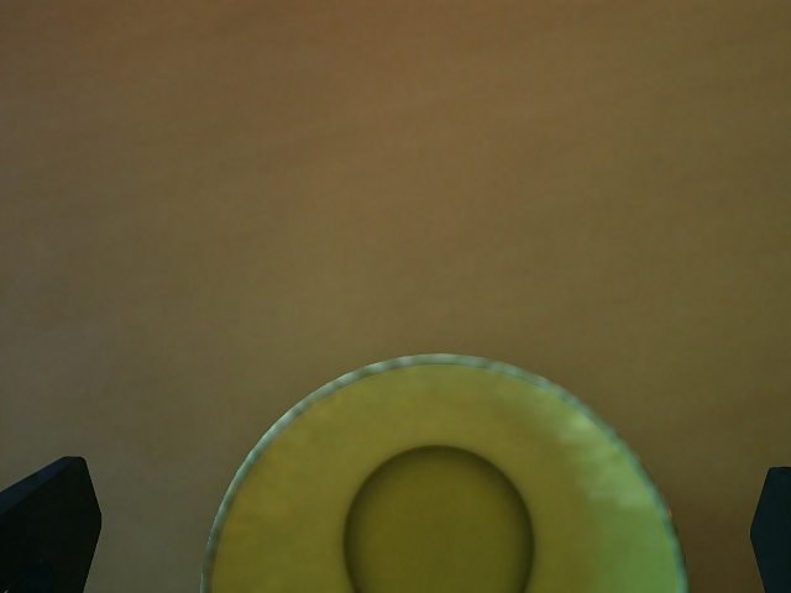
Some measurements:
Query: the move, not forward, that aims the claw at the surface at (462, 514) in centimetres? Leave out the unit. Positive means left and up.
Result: [-1.2, -6.6]
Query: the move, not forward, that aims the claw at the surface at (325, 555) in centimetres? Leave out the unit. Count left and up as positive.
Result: [2.2, -6.3]
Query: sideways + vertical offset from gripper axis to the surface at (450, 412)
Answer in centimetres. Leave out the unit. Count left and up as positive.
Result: [-0.6, -1.9]
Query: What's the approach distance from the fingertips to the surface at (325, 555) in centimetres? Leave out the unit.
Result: 4.2
